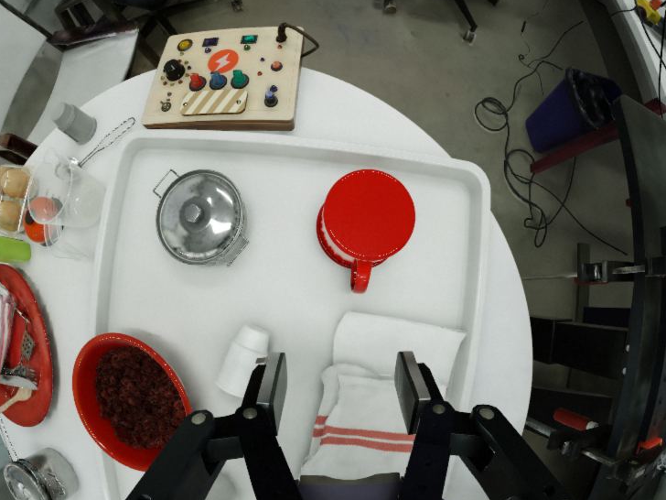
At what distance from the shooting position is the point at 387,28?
3.931 ft

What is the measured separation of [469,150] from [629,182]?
1.00 m

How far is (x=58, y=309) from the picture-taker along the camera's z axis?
32.1 cm

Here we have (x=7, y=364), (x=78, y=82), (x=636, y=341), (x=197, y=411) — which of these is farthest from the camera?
(x=78, y=82)

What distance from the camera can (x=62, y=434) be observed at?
30.0 cm

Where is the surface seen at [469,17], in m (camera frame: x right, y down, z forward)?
(0.639, -1.073, 1.117)

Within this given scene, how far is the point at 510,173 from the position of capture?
3.772 ft

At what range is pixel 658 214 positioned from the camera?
0.22 metres

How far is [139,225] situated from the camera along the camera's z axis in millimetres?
335

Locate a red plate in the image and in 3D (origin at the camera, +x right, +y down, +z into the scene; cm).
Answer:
(21, 409), at (-48.5, 25.3, 28.3)

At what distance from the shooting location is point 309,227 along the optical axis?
34.3 centimetres

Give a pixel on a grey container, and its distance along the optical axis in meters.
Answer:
(65, 113), 0.284 meters

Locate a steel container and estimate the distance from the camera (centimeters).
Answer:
[59,470], 26.4 centimeters

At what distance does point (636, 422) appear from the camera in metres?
0.19

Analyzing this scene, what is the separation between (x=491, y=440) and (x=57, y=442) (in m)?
0.57

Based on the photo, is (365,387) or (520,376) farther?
(520,376)

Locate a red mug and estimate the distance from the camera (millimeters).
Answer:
(366, 226), 265 millimeters

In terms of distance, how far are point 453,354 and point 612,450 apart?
0.750 feet

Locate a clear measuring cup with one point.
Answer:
(69, 191)

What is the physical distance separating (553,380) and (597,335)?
103.6 cm

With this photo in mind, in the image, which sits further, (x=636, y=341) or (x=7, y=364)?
(x=7, y=364)

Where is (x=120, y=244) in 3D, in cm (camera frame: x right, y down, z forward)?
(-25.9, -0.6, 33.1)
